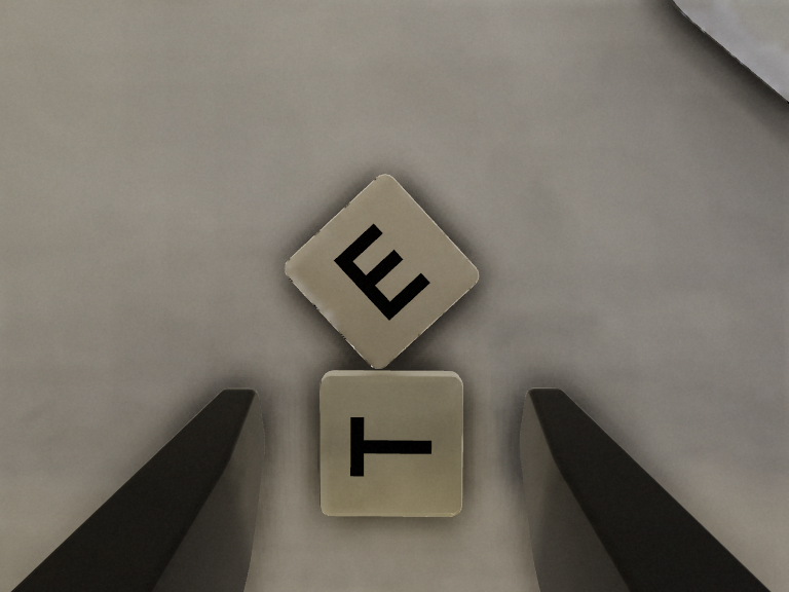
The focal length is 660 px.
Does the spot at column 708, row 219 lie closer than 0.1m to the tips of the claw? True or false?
true
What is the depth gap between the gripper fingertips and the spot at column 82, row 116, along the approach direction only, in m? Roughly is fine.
Approximately 0.03m.
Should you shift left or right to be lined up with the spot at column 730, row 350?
That's right.
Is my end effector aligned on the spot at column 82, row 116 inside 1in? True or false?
false
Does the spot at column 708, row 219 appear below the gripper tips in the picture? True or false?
False.
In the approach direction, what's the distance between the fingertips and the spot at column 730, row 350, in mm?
11mm ahead.
